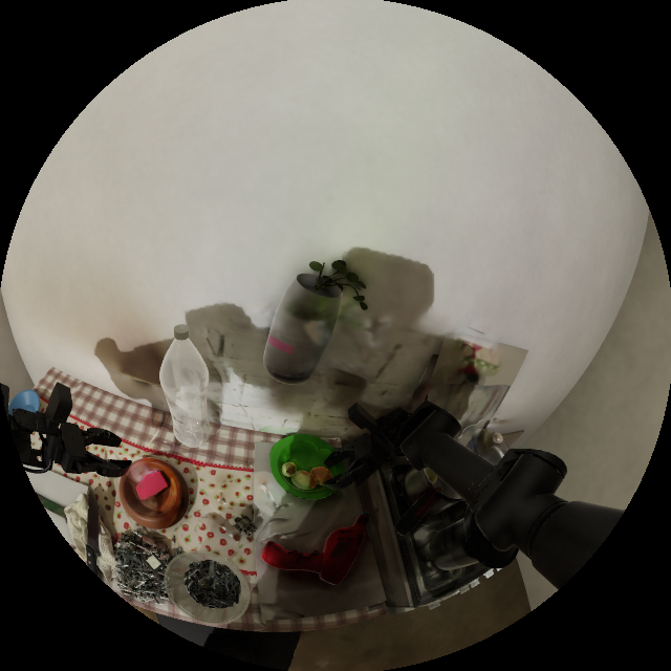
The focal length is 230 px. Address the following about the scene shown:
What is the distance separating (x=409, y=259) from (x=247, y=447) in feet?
2.062

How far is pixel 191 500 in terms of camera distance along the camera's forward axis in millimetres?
381

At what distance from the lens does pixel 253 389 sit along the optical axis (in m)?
0.553

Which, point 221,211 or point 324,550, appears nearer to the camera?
point 221,211

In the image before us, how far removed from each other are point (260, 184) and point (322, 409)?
57.5 cm

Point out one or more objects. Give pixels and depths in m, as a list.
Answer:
- brown bowl (176,499): 0.339 m
- hanging plant container (315,300): 0.332 m
- clear bottle (185,371): 0.375 m

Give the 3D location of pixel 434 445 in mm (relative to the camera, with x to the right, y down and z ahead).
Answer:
(181, 201, 369)

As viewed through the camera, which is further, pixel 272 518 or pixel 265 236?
pixel 272 518

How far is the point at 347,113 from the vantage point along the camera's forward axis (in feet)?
0.850

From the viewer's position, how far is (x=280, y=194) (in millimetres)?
326

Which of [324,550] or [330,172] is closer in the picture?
[330,172]

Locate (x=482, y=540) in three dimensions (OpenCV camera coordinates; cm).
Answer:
(30.2, 42.0, 27.6)

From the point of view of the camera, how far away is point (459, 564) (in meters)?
0.291

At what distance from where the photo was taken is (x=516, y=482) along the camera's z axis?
0.177 metres

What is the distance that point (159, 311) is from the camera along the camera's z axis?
1.289ft

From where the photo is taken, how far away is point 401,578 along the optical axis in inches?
13.42

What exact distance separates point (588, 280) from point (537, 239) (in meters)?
0.529

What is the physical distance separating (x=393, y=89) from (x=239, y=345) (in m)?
0.593
